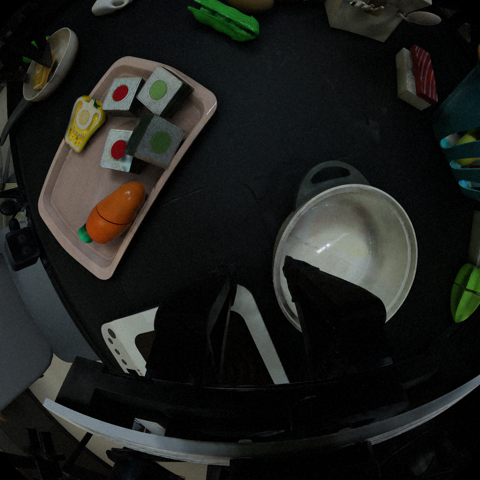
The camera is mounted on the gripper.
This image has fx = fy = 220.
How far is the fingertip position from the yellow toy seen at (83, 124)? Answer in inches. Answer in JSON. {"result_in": 8.9}
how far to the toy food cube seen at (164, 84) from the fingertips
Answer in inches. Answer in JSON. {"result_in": 6.6}
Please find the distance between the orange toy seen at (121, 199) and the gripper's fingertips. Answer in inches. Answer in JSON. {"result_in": 4.8}
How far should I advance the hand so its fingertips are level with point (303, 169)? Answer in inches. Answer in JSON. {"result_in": 2.9}
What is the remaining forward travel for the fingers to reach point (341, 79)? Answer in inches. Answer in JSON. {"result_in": 4.4}
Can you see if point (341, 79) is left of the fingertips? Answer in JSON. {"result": false}
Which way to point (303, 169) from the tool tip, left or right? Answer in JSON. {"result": "right"}
